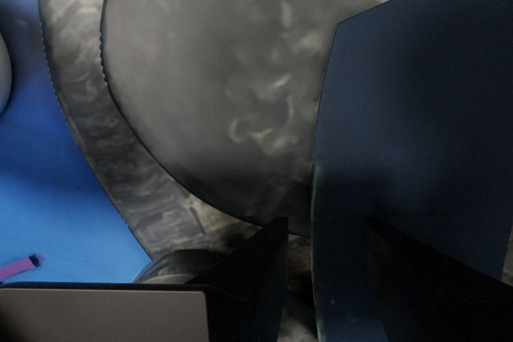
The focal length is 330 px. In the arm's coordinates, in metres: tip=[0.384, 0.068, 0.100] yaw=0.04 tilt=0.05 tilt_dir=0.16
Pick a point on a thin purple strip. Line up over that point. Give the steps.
Thin purple strip: pixel (16, 270)
Where the gripper would land: (322, 221)
Gap right in the picture ≈ -0.136 m
Gap up in the picture ≈ -0.037 m
Picture right, in the arm's axes = (cos(yaw), sin(yaw)) = (cos(0.04), sin(0.04)) = (0.999, 0.040)
Picture up, in the arm's axes = (-sin(yaw), cos(yaw)) = (-0.040, 0.999)
Move = gap right * picture right + gap up * picture up = -0.136 * (0.999, 0.040) + (-0.037) * (-0.040, 0.999) = (-0.134, -0.042) m
New position = tip + move = (0.384, 0.068) + (-0.134, -0.042) = (0.250, 0.026) m
Length of the move = sqrt((-0.134)^2 + (-0.042)^2) = 0.140 m
Lined up already (within 0.02 m)? 0.140 >= 0.02, so no
